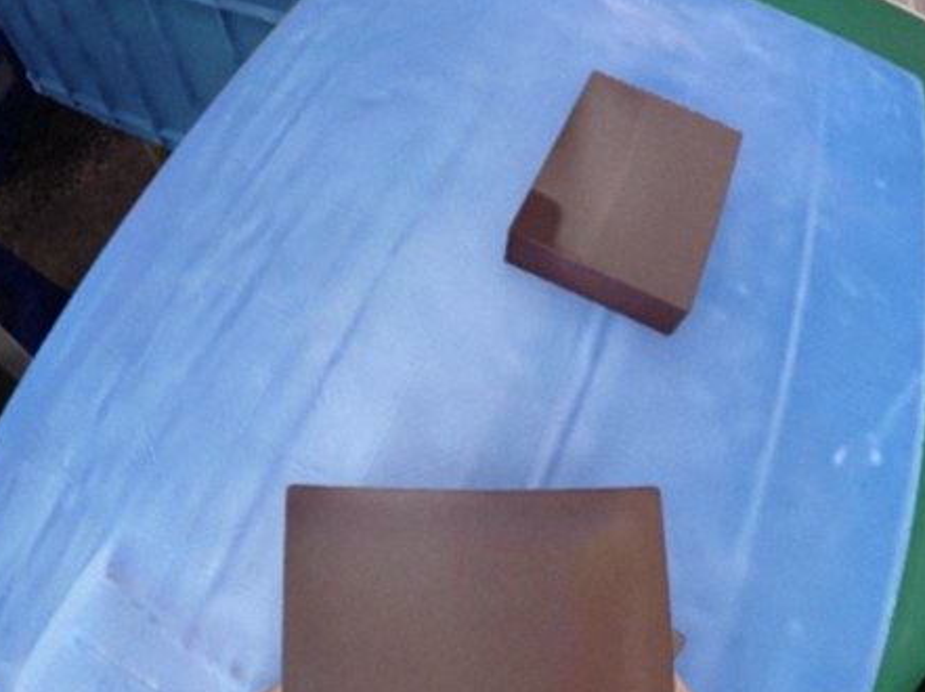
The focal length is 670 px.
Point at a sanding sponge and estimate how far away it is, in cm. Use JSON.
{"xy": [584, 235], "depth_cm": 23.9}
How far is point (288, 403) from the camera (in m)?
0.238
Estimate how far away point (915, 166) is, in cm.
29.2
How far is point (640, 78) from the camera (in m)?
0.312
